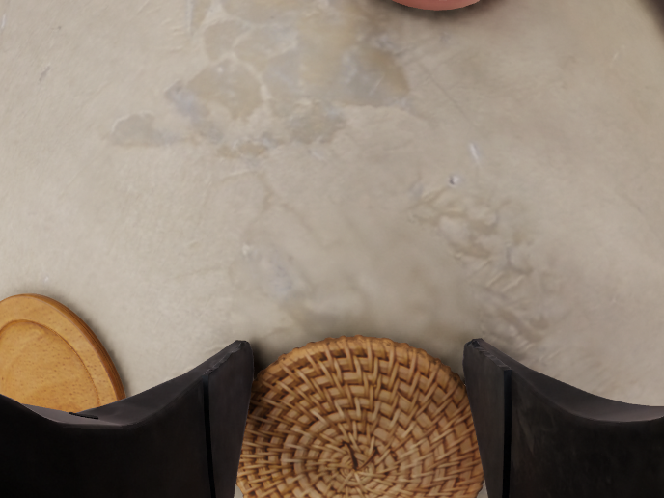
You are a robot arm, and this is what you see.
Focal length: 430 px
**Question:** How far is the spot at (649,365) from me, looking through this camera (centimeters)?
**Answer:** 14.4 cm

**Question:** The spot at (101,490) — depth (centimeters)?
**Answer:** 5.8 cm

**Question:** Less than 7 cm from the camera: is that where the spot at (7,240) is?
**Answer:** No

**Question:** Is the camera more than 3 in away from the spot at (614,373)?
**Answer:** Yes

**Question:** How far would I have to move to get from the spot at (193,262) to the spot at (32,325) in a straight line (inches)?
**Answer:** 3.3 in

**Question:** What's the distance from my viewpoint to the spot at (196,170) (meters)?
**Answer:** 0.151 m

